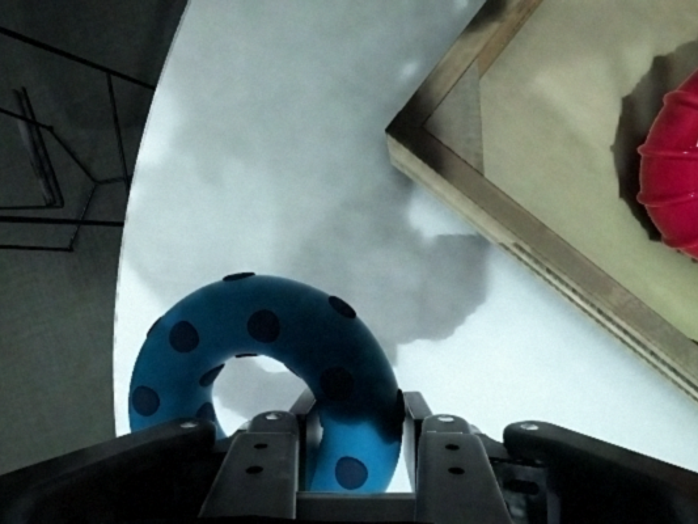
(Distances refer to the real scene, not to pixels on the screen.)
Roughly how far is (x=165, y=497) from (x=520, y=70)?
0.663ft

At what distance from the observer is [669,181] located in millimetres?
142

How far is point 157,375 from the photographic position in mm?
127

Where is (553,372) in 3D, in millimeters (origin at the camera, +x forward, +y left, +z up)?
(180, -98, -53)

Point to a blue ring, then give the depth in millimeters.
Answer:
[369,394], 113 millimeters

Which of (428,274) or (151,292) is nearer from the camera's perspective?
(428,274)

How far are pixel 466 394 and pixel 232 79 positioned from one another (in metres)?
0.195

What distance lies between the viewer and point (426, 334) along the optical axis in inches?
7.40

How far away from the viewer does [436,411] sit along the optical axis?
189 millimetres

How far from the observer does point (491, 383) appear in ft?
0.605

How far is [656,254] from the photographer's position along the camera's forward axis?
6.61 inches

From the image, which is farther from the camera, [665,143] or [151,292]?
[151,292]

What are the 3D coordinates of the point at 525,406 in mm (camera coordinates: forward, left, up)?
(183, -86, -70)

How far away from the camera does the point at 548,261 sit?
0.418ft

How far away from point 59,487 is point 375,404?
73mm

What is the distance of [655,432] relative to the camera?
0.174 meters

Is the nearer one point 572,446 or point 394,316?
point 572,446

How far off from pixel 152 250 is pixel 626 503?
0.213 meters

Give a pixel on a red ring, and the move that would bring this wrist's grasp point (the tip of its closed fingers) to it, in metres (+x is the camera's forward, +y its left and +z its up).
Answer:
(679, 190), offset (0.002, -0.121, 0.081)
